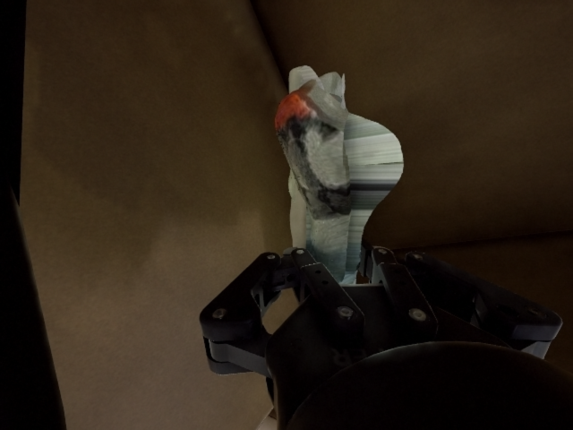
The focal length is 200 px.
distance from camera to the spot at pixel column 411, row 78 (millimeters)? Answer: About 216 millimeters.
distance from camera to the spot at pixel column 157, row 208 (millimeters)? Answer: About 141 millimeters.
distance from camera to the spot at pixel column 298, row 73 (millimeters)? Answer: About 111 millimeters.
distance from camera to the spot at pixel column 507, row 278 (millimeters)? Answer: About 217 millimeters.
